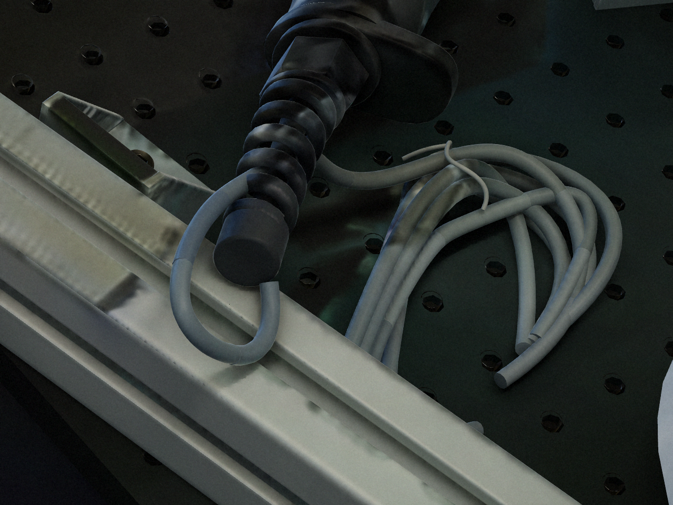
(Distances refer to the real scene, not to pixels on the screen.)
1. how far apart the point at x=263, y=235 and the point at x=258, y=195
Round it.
2 cm
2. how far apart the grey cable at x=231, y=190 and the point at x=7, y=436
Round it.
9 cm
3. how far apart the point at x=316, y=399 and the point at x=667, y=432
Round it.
9 cm
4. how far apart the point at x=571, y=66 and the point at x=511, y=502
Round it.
21 cm
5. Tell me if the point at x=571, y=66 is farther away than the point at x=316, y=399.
yep
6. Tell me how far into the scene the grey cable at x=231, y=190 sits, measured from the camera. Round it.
69 cm
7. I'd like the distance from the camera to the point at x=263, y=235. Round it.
68 cm
